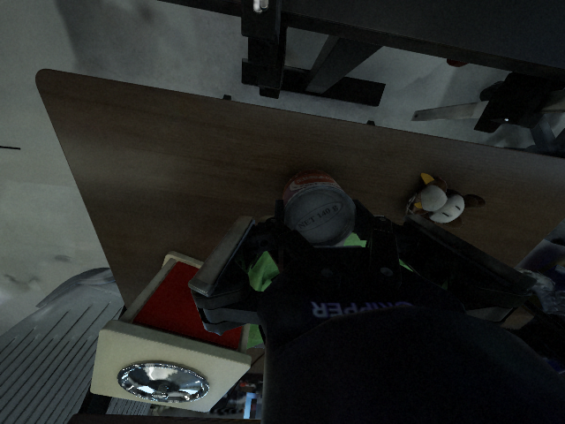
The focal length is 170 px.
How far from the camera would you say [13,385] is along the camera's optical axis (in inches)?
14.43

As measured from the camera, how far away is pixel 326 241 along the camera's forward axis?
0.17 m

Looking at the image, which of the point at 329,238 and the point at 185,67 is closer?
the point at 329,238

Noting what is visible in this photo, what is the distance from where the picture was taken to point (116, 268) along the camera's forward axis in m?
0.27

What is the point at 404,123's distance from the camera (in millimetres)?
809

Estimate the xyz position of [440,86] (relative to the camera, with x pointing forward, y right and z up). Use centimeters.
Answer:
(74.7, 69.4, 55.1)

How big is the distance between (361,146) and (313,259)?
0.526 feet

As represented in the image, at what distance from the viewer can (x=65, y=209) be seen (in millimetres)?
993

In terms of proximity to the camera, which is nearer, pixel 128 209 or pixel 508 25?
pixel 508 25

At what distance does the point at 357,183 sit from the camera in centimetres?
20.6

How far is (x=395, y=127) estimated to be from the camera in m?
0.82

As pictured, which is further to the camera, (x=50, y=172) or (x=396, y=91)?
(x=50, y=172)

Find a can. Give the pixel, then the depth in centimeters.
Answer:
[301, 181], 15.7 centimeters

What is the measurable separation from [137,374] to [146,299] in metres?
0.08

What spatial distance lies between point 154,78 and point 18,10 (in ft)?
1.60

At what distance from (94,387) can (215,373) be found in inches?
5.92

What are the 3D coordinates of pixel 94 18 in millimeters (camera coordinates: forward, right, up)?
(649, -717, 734)

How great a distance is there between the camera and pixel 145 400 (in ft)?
0.72
